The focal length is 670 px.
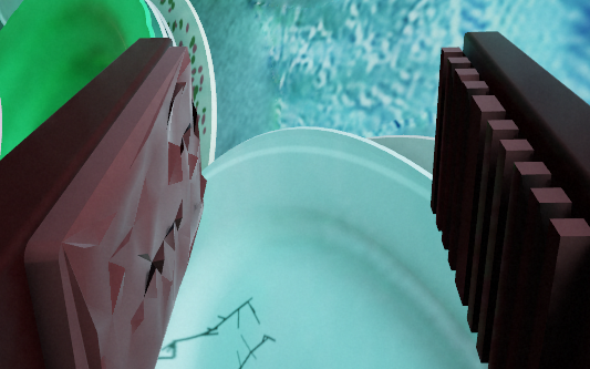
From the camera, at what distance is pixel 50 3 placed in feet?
1.213

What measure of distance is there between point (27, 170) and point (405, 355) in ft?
0.546

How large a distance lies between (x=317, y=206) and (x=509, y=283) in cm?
16.7

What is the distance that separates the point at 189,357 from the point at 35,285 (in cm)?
23.7

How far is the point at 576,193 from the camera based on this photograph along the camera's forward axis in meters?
0.043

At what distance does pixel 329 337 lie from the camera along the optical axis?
21.8 cm

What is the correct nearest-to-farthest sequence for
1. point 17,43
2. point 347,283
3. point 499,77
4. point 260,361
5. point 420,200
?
point 499,77, point 420,200, point 347,283, point 260,361, point 17,43

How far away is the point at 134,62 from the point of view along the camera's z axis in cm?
6.7

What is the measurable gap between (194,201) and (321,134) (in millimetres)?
140

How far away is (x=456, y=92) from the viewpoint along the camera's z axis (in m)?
0.066

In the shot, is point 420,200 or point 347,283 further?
point 347,283

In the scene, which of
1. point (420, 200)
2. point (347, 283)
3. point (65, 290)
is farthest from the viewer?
point (347, 283)

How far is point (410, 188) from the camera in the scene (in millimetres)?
185

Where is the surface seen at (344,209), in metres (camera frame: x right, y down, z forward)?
(0.015, 0.008, 0.206)

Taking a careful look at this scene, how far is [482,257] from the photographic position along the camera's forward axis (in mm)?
58

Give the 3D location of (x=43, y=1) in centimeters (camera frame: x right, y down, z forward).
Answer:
(-14.1, -10.2, 37.5)

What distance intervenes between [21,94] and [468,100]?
387 millimetres

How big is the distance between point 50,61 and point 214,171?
0.184 metres

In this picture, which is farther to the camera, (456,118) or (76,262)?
(456,118)

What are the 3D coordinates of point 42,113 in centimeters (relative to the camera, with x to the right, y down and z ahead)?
(-15.1, -4.2, 40.2)

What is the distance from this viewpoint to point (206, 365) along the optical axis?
26.0 centimetres

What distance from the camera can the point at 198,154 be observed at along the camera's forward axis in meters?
0.079

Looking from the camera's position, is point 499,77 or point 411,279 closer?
point 499,77
